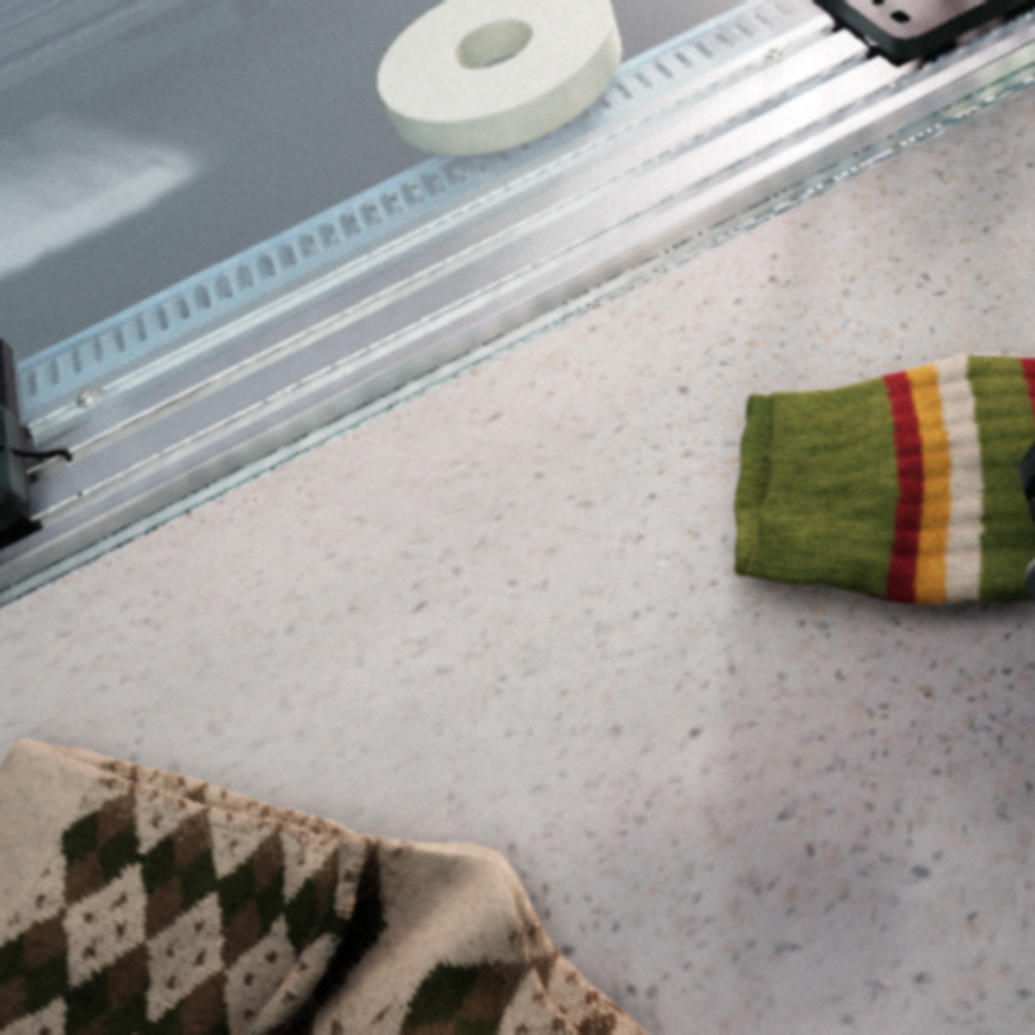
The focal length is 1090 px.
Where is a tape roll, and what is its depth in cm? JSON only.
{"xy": [531, 95], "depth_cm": 50.7}
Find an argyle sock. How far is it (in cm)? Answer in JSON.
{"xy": [589, 1018], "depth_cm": 27.9}
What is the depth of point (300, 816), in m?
0.34
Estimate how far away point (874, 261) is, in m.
0.42
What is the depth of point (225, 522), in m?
0.43
